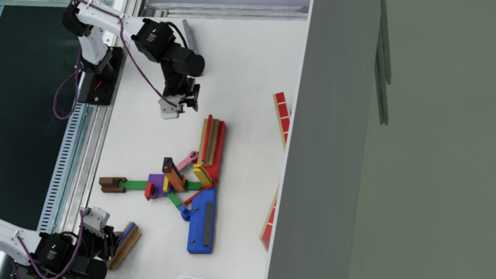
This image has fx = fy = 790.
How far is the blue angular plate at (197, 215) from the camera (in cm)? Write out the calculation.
Physical size ≈ 16.3 cm
Edges: (194, 253), (199, 193)
Size in the image = sqrt((199 - 194)^2 + (253 - 193)^2) = 60 px
Depth = focal length * physical size / size in the image = 790 * 16.3 / 60 = 214.6 cm
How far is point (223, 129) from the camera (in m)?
2.208
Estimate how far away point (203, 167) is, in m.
2.065
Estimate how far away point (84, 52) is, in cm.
221.7
